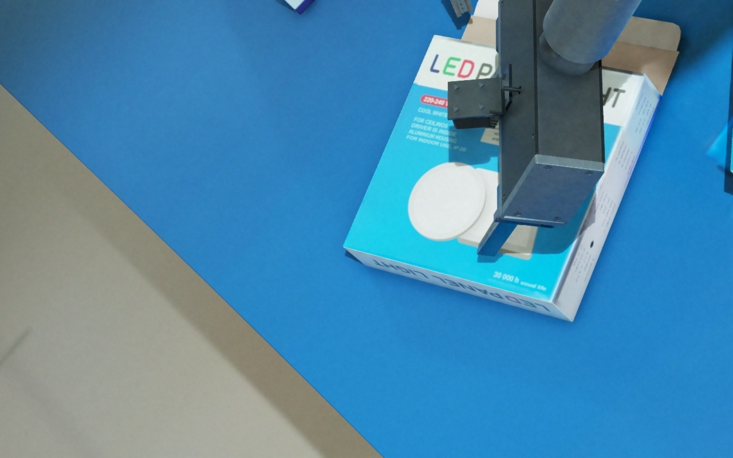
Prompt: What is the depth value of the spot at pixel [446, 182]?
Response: Its depth is about 137 centimeters.

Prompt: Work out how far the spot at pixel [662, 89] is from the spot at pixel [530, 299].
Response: Somewhere around 18 centimeters.

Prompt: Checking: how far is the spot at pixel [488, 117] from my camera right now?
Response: I'd estimate 121 centimeters.

